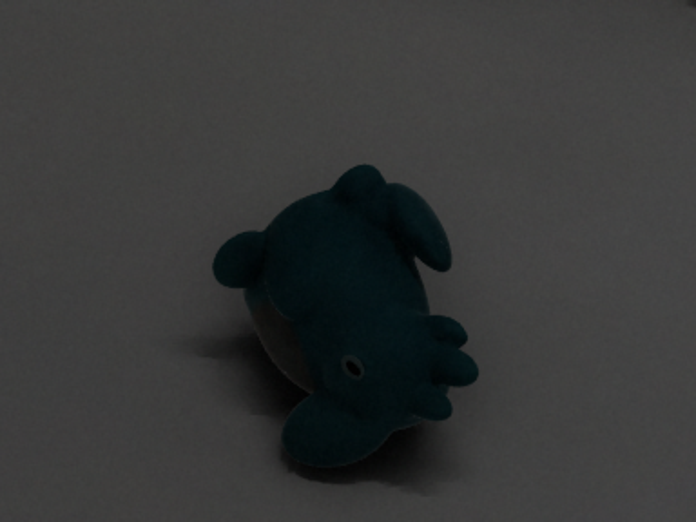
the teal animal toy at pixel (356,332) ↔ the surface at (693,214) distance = 13.7 cm
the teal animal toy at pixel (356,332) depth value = 55.4 cm
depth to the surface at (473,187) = 64.5 cm
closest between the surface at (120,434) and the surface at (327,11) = The surface at (120,434)
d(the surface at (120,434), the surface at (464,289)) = 11.2 cm
